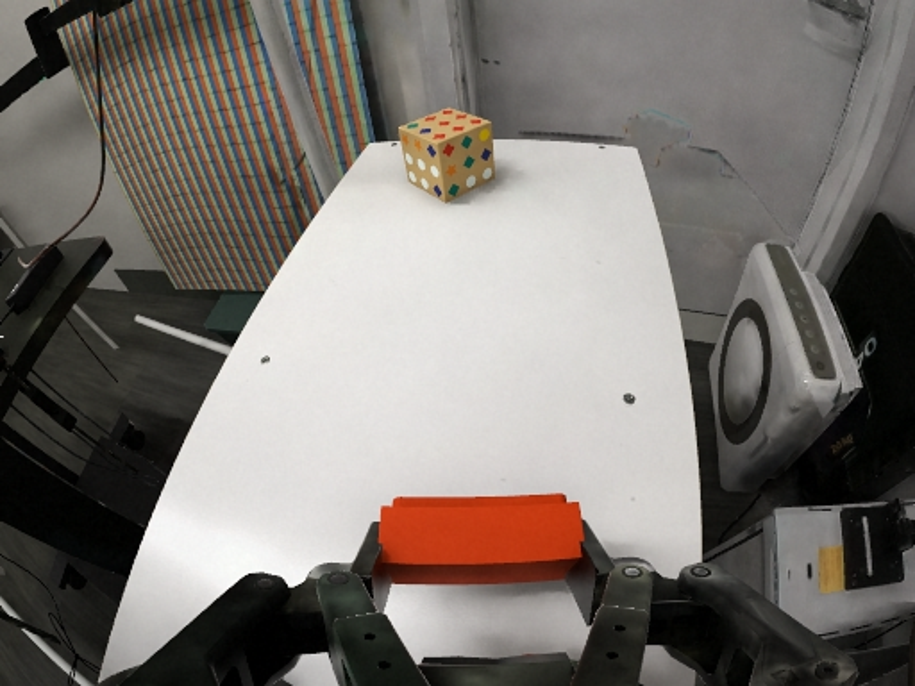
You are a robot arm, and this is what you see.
What's the remaining forward stroke to the puzzle cube?
=> 18.6 cm.
Before approaching the puzzle cube, how far must I move horizontally and vertically to be lined up?
=> Left 1.1 cm; up 21.9 cm.
